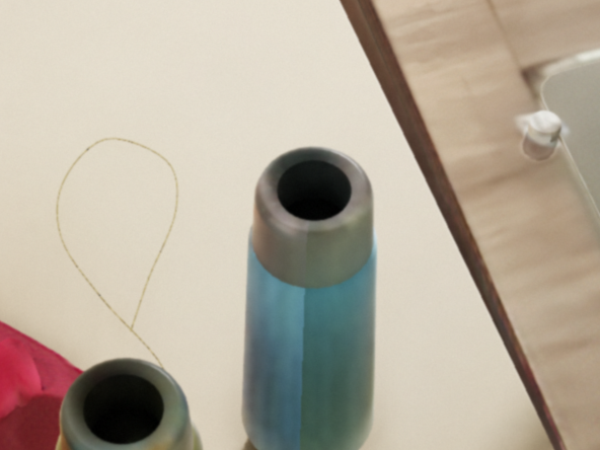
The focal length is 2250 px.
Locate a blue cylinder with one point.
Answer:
(328, 286)

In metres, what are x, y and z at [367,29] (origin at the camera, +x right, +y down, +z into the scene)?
(0.030, -0.086, 0.993)

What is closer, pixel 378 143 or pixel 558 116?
pixel 378 143

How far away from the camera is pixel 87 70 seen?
846 millimetres

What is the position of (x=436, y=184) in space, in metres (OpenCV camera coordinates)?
(0.057, -0.017, 0.941)

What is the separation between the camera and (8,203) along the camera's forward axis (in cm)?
81.0

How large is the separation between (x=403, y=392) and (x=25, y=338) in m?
0.131

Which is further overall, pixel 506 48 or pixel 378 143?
pixel 506 48

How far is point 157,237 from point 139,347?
0.046 metres

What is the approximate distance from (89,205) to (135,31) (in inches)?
3.25

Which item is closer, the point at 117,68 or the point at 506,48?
the point at 117,68

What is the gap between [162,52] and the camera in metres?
0.851

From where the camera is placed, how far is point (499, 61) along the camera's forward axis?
91.6cm

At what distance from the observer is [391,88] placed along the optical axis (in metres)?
0.976

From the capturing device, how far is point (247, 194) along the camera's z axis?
0.813m

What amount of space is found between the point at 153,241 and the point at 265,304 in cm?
14.4

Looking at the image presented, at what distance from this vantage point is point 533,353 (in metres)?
0.835

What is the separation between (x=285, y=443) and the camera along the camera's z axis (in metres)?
0.722
